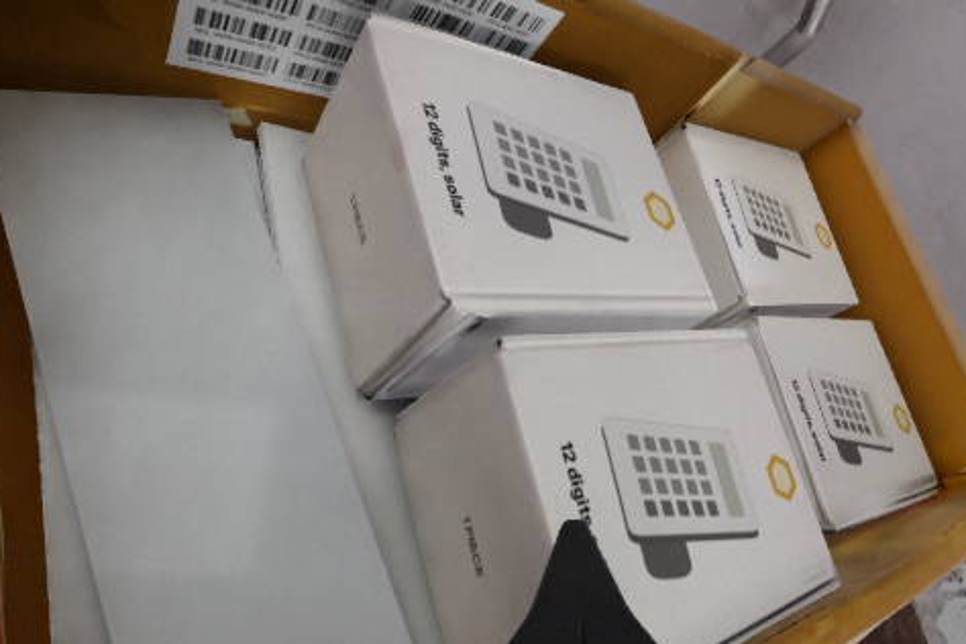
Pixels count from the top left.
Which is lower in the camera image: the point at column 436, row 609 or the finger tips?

the point at column 436, row 609

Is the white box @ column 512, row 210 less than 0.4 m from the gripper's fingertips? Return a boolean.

true

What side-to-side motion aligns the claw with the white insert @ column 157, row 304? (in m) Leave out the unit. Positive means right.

-0.15

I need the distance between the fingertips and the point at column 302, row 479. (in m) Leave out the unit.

0.15

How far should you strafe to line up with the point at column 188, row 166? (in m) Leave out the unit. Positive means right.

-0.16

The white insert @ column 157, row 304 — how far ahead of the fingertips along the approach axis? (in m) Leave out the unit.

0.12

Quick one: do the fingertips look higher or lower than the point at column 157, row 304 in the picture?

lower

